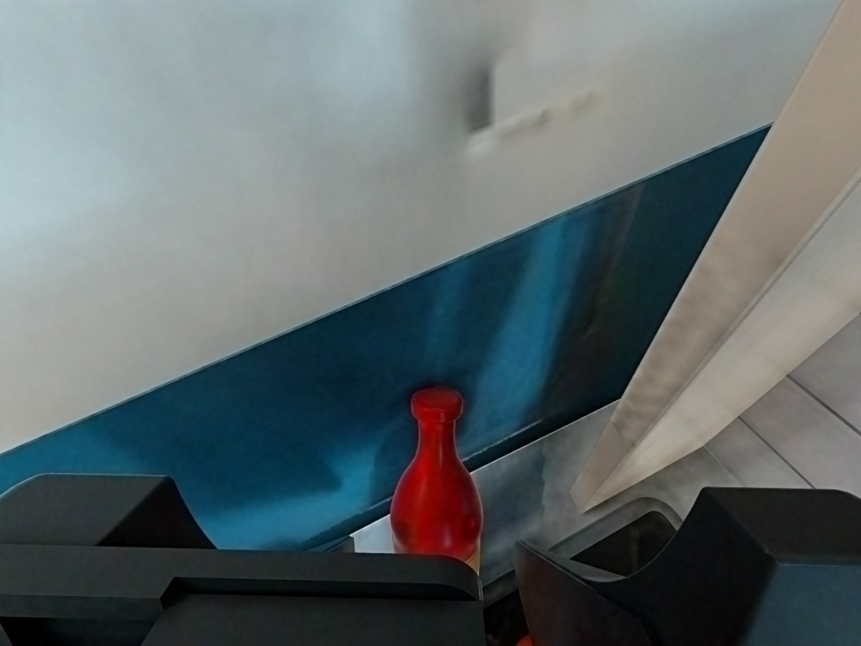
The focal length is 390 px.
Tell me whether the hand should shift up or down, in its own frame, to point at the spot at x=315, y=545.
down
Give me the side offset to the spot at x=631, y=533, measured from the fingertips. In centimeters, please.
right: 8.9 cm
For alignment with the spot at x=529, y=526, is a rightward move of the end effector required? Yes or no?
yes
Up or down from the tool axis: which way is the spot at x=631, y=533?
down
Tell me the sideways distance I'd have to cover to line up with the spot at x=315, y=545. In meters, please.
left: 0.065 m
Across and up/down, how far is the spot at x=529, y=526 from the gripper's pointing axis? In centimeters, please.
right: 4.5 cm and down: 2.5 cm
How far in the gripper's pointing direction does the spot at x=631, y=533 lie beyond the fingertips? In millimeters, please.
25 mm
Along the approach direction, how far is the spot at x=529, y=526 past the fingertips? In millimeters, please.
33 mm
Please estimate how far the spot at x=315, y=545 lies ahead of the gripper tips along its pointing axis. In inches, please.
1.8 in
